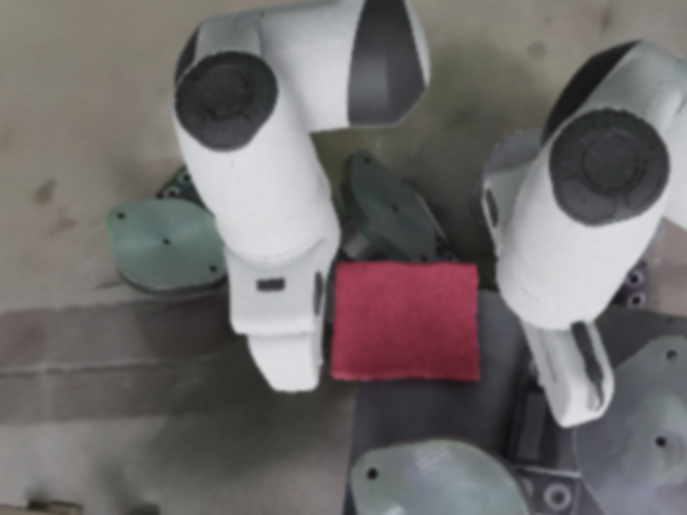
(1) Depth reading at the grey bracket located at 448,497, in inches?
Solution: 29.1
(2) Say the depth of the surface at 462,37. Give it in inches.
Solution: 52.1
(3) From where this photo was taken, how far away is the surface at 230,345, in inches?
Solution: 47.9
(4) Need depth of the surface at 212,218 from the camera. Give it in inches.
Solution: 47.6
(5) Of the surface at 671,55 and the surface at 340,448, which sits deeper in the scene?
Solution: surface at 340,448
(6) Tell me the distance from the camera to the surface at 185,269. Give it in inches.
Solution: 45.8
(7) The surface at 340,448 and the grey bracket located at 448,497: distance, in inches?
Solution: 17.0
(8) Tell me the distance from the viewpoint to the surface at 429,220. Give it in inches.
Solution: 45.6
